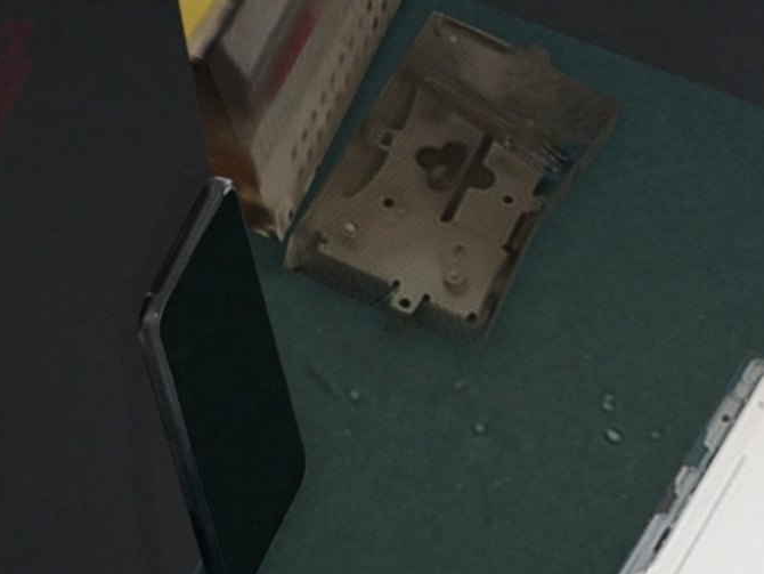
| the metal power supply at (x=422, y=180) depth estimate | 1.9 metres |
